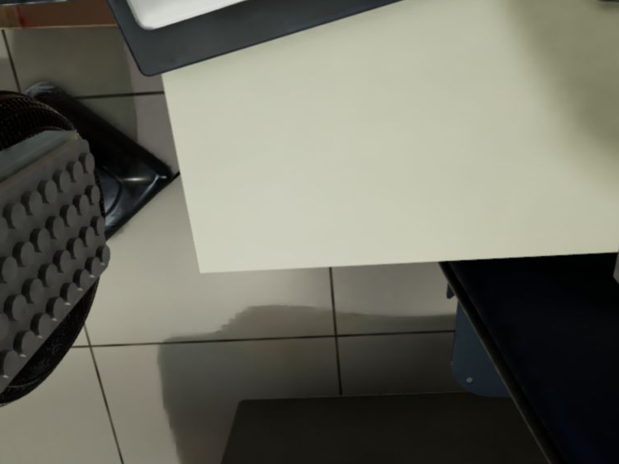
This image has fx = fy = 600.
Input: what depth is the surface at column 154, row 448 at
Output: About 1.55 metres.
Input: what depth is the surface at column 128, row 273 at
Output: About 1.34 metres.
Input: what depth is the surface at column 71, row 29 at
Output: About 1.14 metres.
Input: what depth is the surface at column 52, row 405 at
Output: About 1.51 metres.
